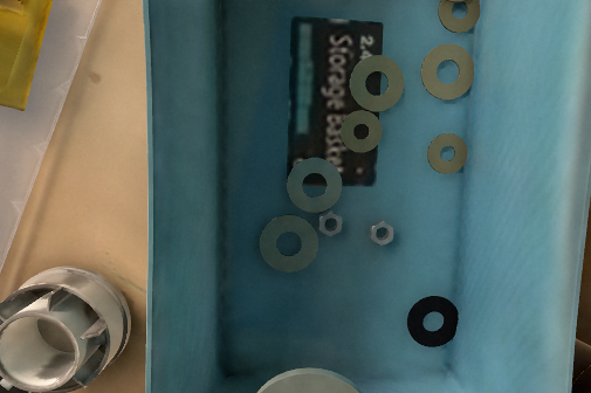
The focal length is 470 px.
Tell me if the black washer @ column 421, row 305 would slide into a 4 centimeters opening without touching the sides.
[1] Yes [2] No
1
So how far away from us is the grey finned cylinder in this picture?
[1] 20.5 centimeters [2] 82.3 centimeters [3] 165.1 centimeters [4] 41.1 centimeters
1
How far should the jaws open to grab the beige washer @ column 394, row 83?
2.2 centimeters.
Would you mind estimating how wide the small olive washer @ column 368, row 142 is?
1.7 centimeters.
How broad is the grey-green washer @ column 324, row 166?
2.3 centimeters.
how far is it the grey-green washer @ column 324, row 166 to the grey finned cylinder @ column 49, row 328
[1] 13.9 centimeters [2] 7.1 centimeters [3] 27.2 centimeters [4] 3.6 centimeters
1
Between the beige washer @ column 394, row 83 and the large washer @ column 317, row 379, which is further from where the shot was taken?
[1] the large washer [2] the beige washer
2
